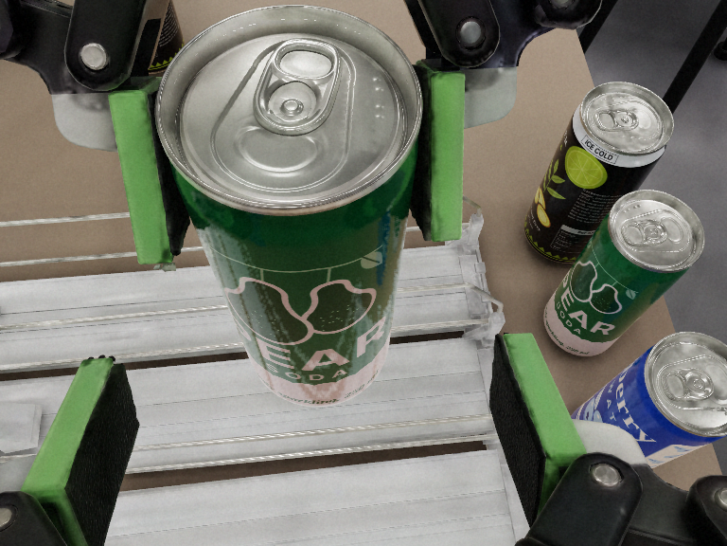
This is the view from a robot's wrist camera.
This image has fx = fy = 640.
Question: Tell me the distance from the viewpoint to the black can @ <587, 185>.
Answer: approximately 392 millimetres

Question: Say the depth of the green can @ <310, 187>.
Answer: approximately 118 millimetres

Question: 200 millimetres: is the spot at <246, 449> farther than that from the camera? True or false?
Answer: true

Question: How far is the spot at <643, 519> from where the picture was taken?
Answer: approximately 105 millimetres

